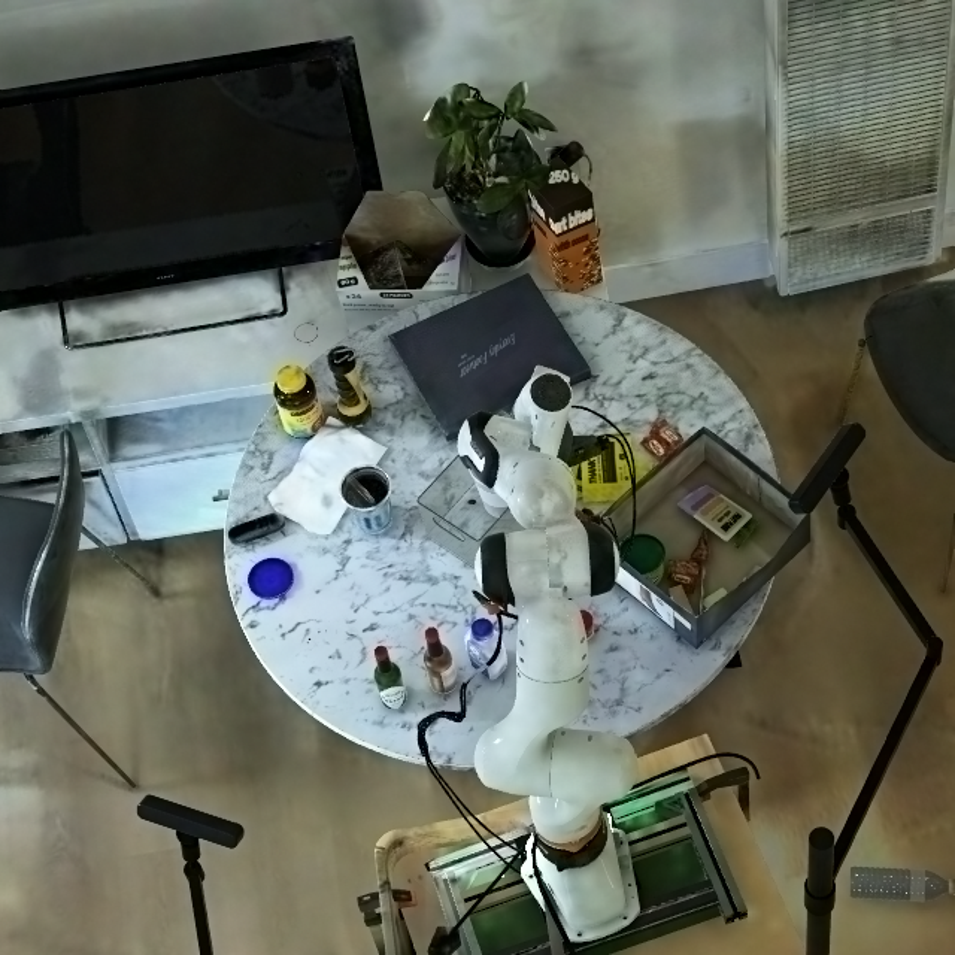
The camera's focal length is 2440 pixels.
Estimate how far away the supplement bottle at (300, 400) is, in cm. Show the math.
True size ≈ 8.1 cm
Endpoints: (277, 408), (317, 396)
Apparent size = sqrt((317 - 277)^2 + (408 - 396)^2) = 42 px
Distance = focal length * true size / apparent size = 2440 * 8.1 / 42 = 470.6 cm
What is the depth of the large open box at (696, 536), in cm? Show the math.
True size ≈ 33.5 cm
Endpoints: (632, 598), (765, 472)
Apparent size = sqrt((765 - 632)^2 + (598 - 472)^2) = 183 px
Distance = focal length * true size / apparent size = 2440 * 33.5 / 183 = 446.7 cm
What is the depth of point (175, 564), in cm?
546.7
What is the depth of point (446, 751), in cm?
433.1
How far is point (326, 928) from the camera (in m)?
4.952
